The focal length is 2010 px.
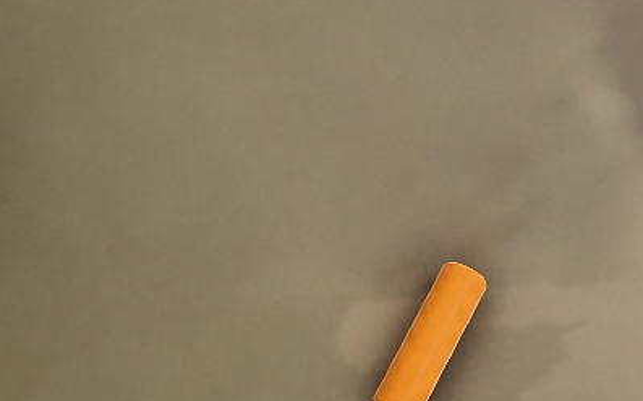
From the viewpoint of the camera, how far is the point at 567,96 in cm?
55.4

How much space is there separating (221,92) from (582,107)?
100 mm

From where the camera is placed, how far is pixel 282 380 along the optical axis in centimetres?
53.7

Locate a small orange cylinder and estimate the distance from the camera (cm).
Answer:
(421, 372), 52.2 cm

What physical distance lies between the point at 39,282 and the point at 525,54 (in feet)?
0.49

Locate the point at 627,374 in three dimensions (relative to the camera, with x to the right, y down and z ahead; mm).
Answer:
(81, 46, 530)

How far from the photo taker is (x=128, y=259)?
21.65 inches

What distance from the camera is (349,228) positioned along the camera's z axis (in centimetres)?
54.8

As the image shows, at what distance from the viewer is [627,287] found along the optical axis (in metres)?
0.54

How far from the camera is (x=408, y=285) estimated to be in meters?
0.54

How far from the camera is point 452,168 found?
550mm

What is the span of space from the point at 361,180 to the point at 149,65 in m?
0.07

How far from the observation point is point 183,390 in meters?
0.54

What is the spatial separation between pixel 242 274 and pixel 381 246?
3.9cm

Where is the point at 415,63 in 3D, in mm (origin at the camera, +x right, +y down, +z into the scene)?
(26, -38, 560)
